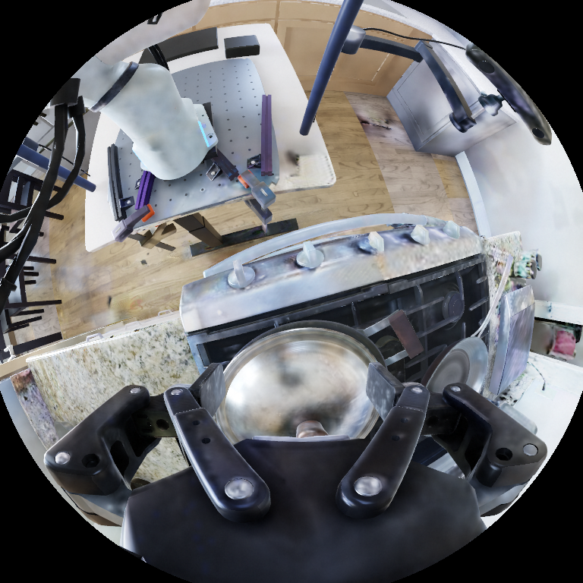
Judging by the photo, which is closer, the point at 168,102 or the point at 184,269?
the point at 168,102

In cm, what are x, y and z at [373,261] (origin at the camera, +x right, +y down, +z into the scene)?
(15.2, -5.5, 36.9)

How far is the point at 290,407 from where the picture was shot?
0.240 m

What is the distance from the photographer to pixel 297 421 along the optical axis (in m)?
0.240

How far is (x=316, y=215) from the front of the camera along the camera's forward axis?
1.293 m

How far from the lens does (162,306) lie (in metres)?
1.208

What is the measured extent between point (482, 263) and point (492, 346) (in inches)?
11.91

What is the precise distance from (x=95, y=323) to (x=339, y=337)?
1817mm

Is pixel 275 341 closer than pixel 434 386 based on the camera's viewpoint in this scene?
Yes

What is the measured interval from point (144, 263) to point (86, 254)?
2.119 feet

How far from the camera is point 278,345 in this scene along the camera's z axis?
0.272m

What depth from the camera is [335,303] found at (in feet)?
1.170

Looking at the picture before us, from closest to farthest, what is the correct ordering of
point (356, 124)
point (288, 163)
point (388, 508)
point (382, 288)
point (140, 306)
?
point (388, 508)
point (382, 288)
point (288, 163)
point (140, 306)
point (356, 124)

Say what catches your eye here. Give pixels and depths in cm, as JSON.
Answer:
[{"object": "grate", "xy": [423, 341], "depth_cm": 38.7}, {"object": "oven door handle", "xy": [226, 266], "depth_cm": 42.4}, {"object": "stove knob", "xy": [311, 256], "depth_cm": 34.8}]

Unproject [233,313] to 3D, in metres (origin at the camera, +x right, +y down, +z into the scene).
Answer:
(-0.097, 0.037, 0.344)

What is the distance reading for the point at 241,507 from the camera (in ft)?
0.075

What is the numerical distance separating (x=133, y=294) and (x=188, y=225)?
91.8cm

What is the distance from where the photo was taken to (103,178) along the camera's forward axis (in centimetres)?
36.3
